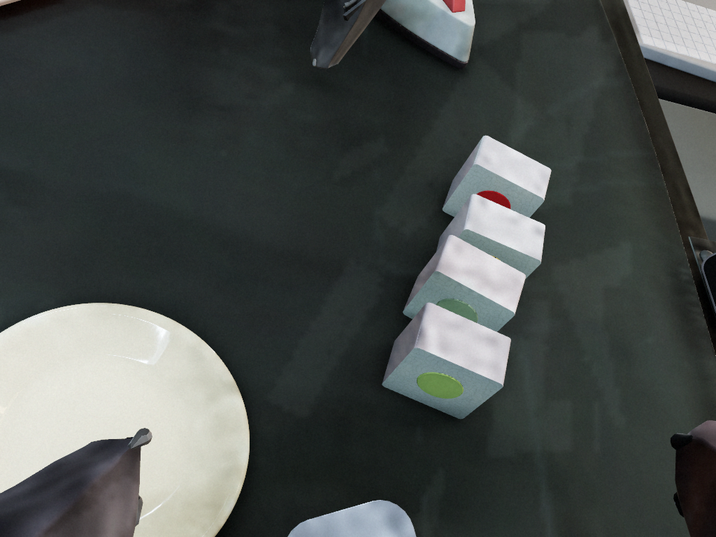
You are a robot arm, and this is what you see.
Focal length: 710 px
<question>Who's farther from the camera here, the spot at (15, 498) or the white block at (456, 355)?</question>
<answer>The white block at (456, 355)</answer>
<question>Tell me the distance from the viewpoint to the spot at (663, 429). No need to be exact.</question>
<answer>32 cm</answer>
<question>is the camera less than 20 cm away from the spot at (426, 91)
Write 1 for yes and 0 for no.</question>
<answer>0</answer>
